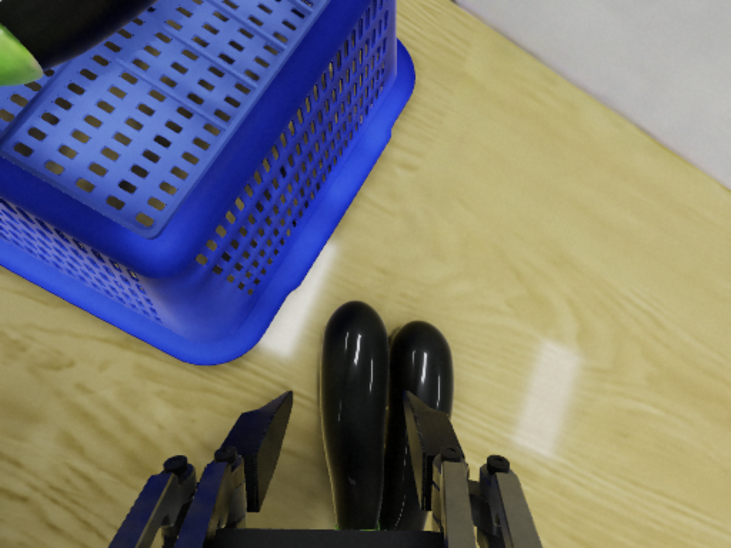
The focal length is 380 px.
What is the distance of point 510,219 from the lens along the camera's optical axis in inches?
11.56

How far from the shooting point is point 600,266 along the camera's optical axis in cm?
30.6

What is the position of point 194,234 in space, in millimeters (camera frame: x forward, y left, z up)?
(147, 66, 15)

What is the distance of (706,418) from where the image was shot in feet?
1.013

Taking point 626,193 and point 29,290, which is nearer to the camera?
point 29,290

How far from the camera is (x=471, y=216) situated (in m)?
0.287

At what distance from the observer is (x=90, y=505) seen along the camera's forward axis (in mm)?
215

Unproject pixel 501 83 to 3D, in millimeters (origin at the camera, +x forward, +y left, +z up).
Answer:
(307, -110, 154)

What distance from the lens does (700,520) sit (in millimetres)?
296

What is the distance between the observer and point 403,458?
0.221 meters

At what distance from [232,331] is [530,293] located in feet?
0.709

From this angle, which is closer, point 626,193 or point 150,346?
point 150,346

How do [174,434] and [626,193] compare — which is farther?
[626,193]

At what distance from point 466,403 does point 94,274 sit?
0.238m

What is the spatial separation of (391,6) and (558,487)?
33.3cm

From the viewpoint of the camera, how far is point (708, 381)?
31.4 centimetres

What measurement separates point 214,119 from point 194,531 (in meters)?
0.136

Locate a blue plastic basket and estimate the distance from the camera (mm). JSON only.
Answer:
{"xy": [64, 226], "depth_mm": 139}
